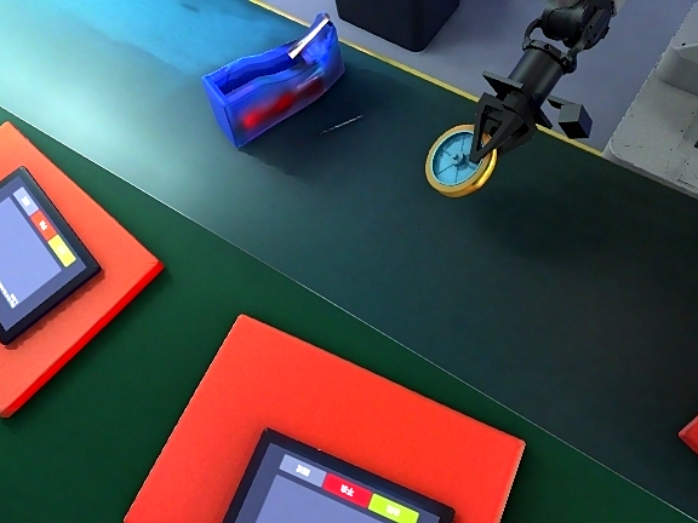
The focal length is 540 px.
<question>From the camera's viewpoint, is the tablet at pixel (15, 251) closer in than pixel (691, 145)? Return a boolean.</question>
<answer>true</answer>
<question>How much distance lies between the tablet at pixel (15, 251) and the blue tape dispenser at pixel (239, 97), point to point?</question>
<answer>Around 40.2 cm.</answer>
<question>distance from pixel (432, 76) to the orange-red slab at pixel (0, 369)?</question>
<answer>That's roughly 154.3 cm.</answer>
<question>So how far is pixel (4, 139) from the yellow ring at pixel (451, 173)?</question>
<answer>Best guess: 73.7 cm.</answer>
<question>Depth of the yellow ring at pixel (451, 173) from the viewer?</question>
<answer>Its depth is about 72.6 cm.</answer>
